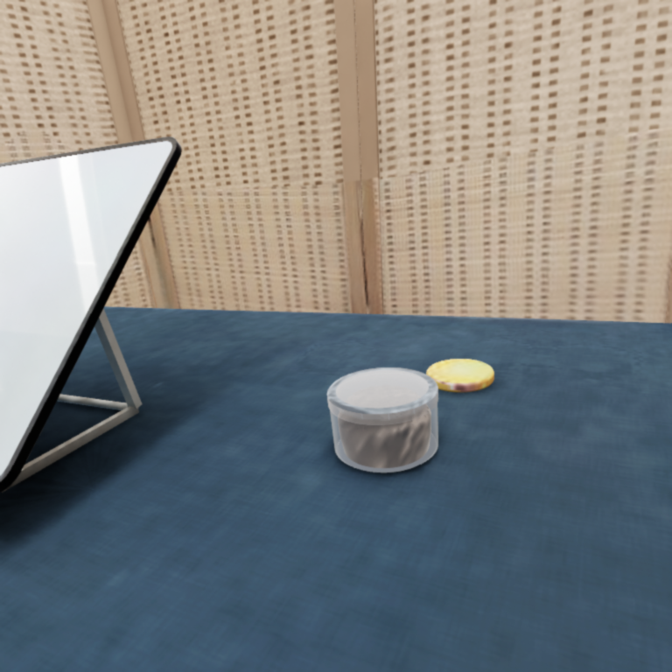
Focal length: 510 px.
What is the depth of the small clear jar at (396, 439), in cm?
28.0
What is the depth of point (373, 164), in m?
0.86
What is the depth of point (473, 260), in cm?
82.7
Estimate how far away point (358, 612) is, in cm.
18.5
